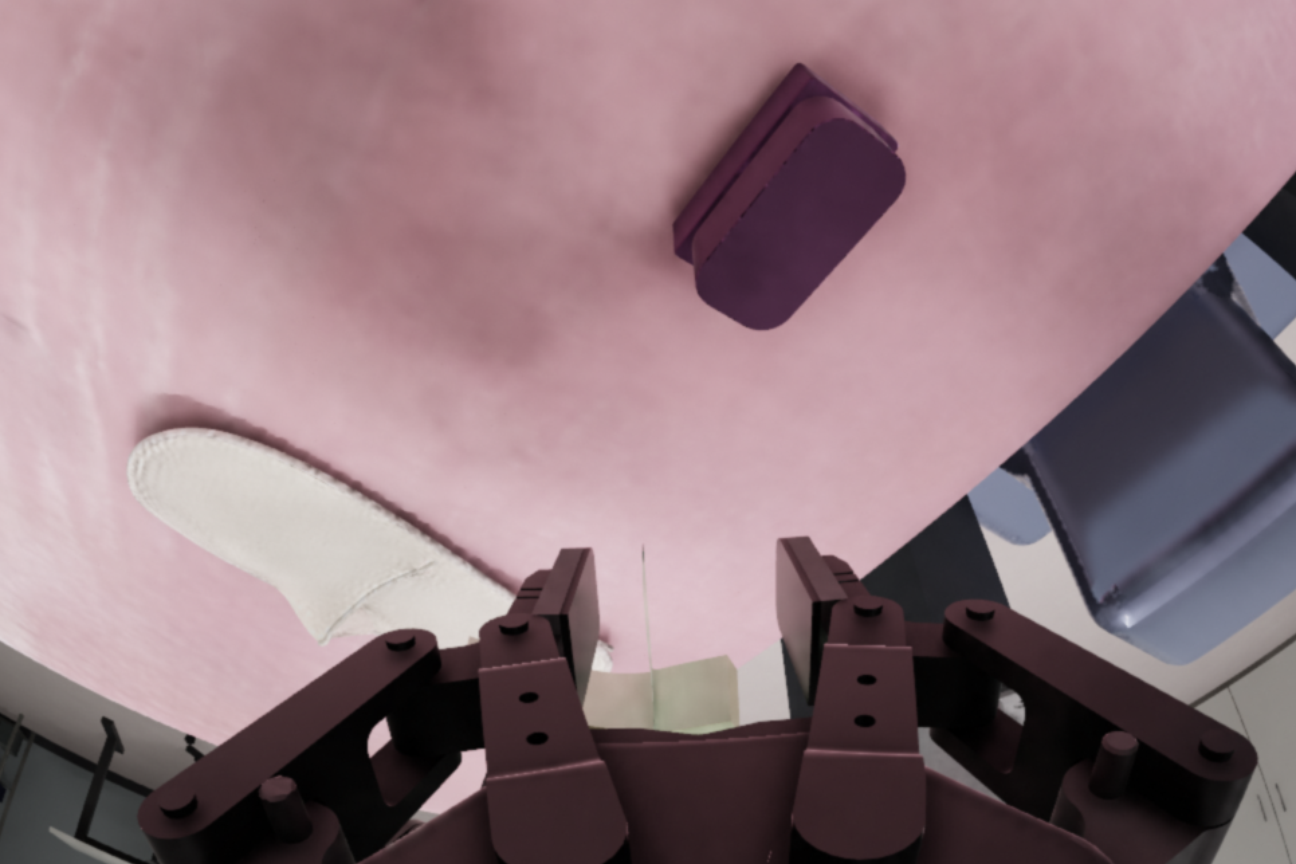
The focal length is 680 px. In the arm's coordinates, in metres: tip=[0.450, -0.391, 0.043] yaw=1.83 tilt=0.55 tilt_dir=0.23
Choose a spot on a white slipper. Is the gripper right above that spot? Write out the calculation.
White slipper: at (291, 527)
Where the gripper would land: (676, 330)
Error right in the image ≈ -0.173 m
Error up in the image ≈ -0.079 m
Image right, in the arm's axes = (cos(yaw), sin(yaw)) = (cos(1.83), sin(1.83)) = (-0.256, 0.967)
Image up, in the arm's axes = (-sin(yaw), cos(yaw)) = (-0.967, -0.256)
Move = error right × image right + error up × image up = -0.173 × (-0.256, 0.967) + (-0.079) × (-0.967, -0.256) = (0.121, -0.147) m
Target = tip + move = (0.450, -0.391) + (0.121, -0.147) = (0.571, -0.538) m
Length of the move = √(0.121² + (-0.147)²) = 0.190 m
Lined up (within 0.02 m)? 0.190 ≥ 0.02, so no
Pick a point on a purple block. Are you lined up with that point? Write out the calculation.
Purple block: at (746, 232)
Where the gripper would land: (676, 330)
Error right in the image ≈ 0.018 m
Error up in the image ≈ 0.054 m
Image right, in the arm's axes = (cos(yaw), sin(yaw)) = (cos(1.83), sin(1.83)) = (-0.256, 0.967)
Image up, in the arm's axes = (-sin(yaw), cos(yaw)) = (-0.967, -0.256)
Move = error right × image right + error up × image up = 0.018 × (-0.256, 0.967) + 0.054 × (-0.967, -0.256) = (-0.057, 0.004) m
Target = tip + move = (0.450, -0.391) + (-0.057, 0.004) = (0.393, -0.387) m
Length of the move = √((-0.057)² + 0.004²) = 0.057 m
Lined up (within 0.02 m)? 0.057 ≥ 0.02, so no
